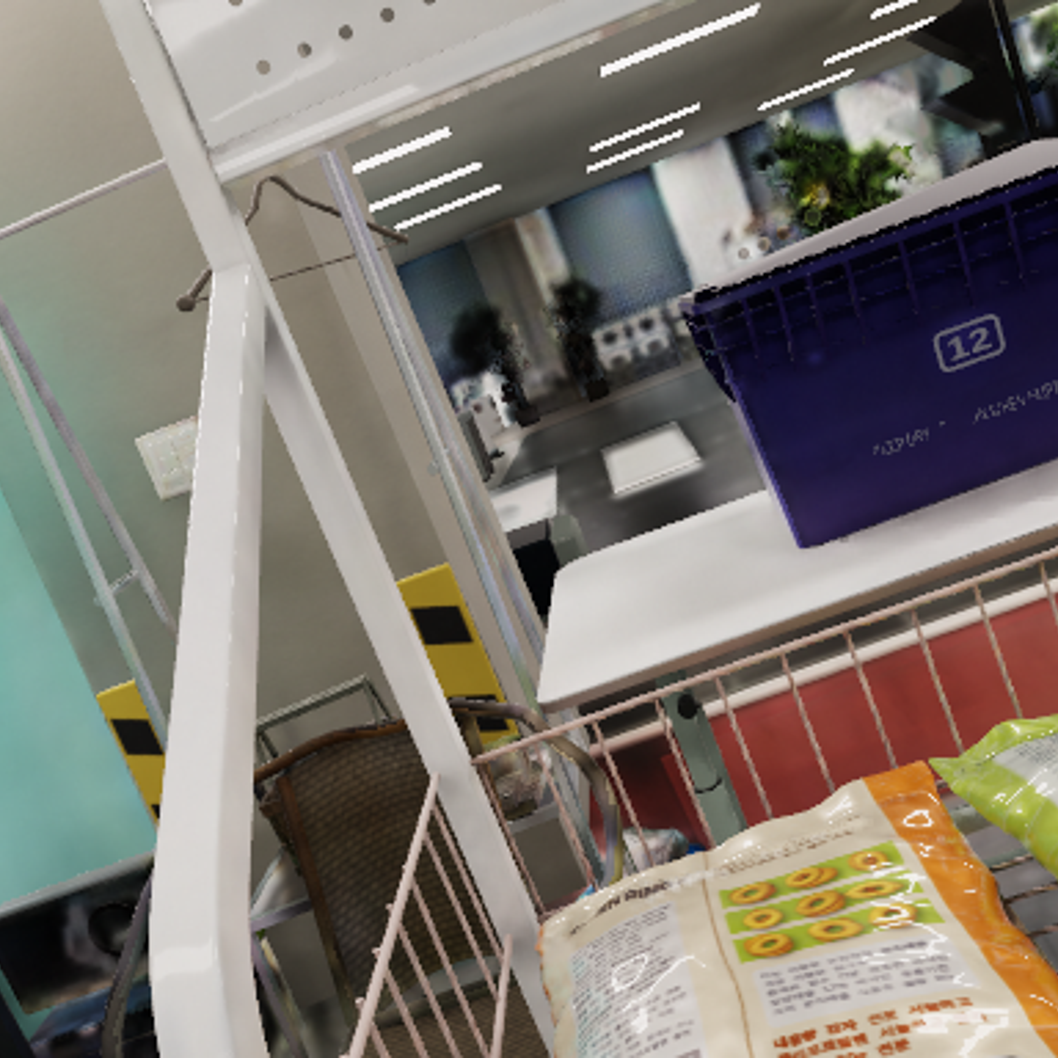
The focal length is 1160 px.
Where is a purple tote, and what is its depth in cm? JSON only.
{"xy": [830, 332], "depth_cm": 127.6}
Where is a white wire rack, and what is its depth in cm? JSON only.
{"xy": [216, 84], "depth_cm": 41.6}
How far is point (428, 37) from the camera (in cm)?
41.2
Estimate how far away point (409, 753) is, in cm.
154.0
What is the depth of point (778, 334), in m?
1.278
